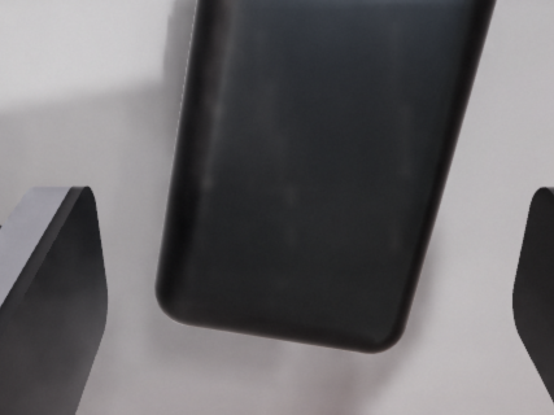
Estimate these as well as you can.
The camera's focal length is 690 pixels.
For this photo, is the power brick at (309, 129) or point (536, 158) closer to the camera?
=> power brick at (309, 129)
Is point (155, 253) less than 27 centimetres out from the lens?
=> yes
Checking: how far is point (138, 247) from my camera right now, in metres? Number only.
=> 0.193
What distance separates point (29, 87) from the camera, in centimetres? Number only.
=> 17.9
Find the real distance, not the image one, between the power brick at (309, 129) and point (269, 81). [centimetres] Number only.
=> 0.8
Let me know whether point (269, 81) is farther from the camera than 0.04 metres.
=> yes
